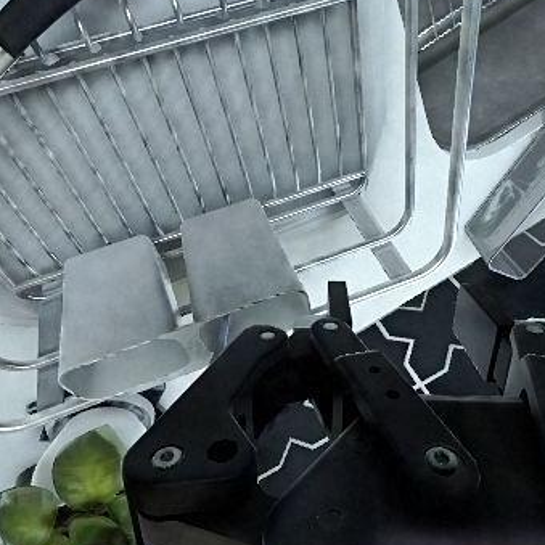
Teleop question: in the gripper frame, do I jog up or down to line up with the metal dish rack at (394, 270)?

Down

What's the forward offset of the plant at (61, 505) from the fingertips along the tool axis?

85 millimeters

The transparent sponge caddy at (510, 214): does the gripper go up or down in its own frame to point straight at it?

Down

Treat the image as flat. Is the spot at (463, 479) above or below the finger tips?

Below

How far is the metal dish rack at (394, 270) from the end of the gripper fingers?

140 millimeters

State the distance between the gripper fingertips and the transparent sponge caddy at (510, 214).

307 millimeters

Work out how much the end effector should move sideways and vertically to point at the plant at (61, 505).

Left 245 millimeters / down 230 millimeters

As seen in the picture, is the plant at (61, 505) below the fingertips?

Yes

